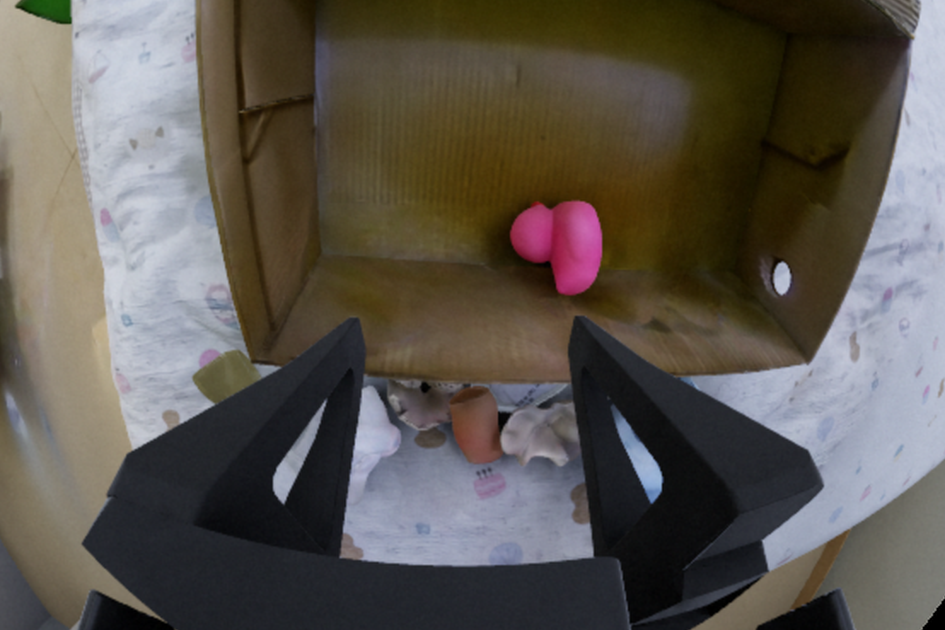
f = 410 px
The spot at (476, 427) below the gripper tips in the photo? yes
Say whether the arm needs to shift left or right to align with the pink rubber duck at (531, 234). right
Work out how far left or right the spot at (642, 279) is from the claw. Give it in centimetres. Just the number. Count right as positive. +10.8
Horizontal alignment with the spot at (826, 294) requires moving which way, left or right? right
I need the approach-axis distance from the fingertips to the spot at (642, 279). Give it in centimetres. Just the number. 10.3
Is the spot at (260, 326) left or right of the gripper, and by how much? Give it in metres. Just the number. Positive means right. -0.085
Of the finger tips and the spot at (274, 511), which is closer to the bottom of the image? the spot at (274, 511)
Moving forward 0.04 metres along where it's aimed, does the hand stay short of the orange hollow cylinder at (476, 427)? yes
